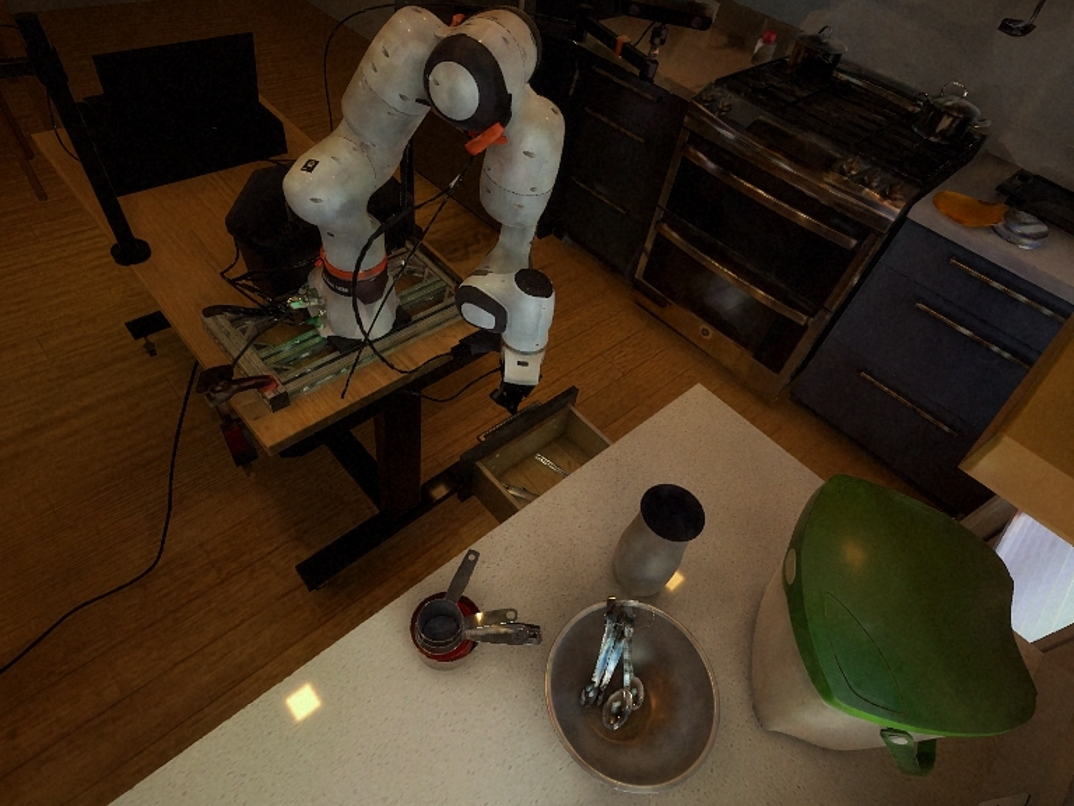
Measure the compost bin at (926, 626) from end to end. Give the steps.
Physical span ~ 26.6 cm
Opposite edges: (868, 748), (943, 513)
Span in the image = sqrt((943 - 868)**2 + (748 - 513)**2) = 247 px
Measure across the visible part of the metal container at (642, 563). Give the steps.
Physical span ~ 7.6 cm
Opposite edges: (628, 524), (683, 555)
Span in the image = sqrt((683 - 628)**2 + (555 - 524)**2) = 63 px
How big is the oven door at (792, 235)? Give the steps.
Physical span ~ 74.0 cm
Opposite edges: (667, 171), (862, 272)
Span in the image = sqrt((862 - 667)**2 + (272 - 171)**2) = 220 px
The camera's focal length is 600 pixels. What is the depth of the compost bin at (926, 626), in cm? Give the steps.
Distance = focal length * physical span / span in the image = 600 * 26.6 / 247 = 64.6 cm
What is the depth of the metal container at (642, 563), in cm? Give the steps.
Distance = focal length * physical span / span in the image = 600 * 7.6 / 63 = 72.4 cm
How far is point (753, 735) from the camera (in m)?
0.723
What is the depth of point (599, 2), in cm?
227.0
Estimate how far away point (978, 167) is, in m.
1.924
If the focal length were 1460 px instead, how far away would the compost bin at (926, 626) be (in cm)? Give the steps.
Distance = focal length * physical span / span in the image = 1460 * 26.6 / 247 = 157.2 cm
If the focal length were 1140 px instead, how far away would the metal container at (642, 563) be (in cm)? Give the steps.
Distance = focal length * physical span / span in the image = 1140 * 7.6 / 63 = 137.5 cm
